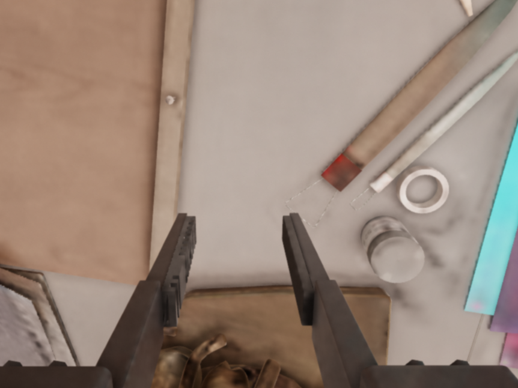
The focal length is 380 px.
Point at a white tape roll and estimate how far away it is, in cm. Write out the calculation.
Pixel: (419, 170)
Edge pixels: (404, 171), (439, 206)
Apparent size = sqrt((439 - 404)^2 + (206 - 171)^2) = 49 px
Physical size ≈ 4.7 cm
Distance = focal length * physical size / apparent size = 380 * 4.7 / 49 = 36.4 cm
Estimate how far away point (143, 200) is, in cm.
41.0
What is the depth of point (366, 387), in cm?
6.3
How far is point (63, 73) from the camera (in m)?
0.382
